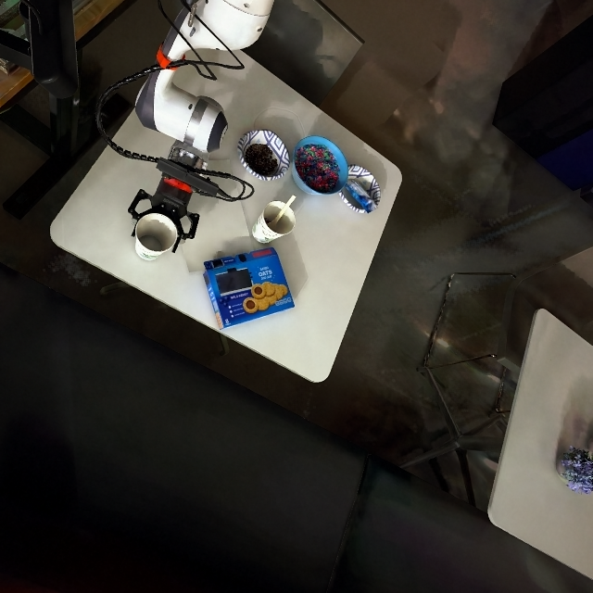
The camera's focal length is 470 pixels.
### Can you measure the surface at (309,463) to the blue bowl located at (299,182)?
Roughly 84 centimetres.

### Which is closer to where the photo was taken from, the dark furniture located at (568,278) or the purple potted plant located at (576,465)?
The purple potted plant, by the look of it.

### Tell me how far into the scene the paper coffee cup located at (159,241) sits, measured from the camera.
Approximately 113 centimetres.

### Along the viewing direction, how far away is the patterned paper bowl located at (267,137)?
Somewhere near 131 centimetres.

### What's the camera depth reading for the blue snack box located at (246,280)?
Around 117 centimetres.

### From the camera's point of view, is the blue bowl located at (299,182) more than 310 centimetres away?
no

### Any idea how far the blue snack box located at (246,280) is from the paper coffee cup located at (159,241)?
That's roughly 23 centimetres.

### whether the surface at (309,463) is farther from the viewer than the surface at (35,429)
yes

